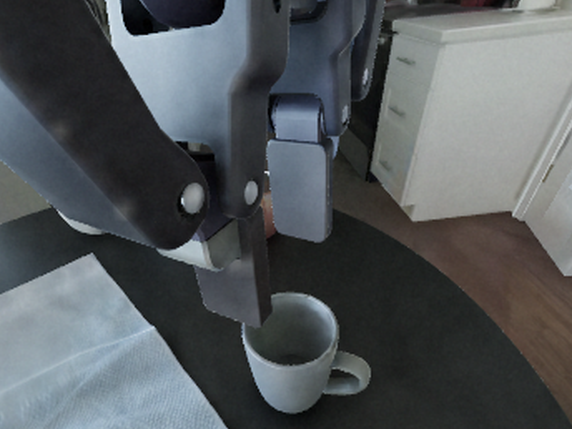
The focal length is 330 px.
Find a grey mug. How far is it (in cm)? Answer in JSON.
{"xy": [296, 343], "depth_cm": 38.3}
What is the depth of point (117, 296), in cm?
50.8
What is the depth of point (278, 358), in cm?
39.2
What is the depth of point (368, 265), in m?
0.518
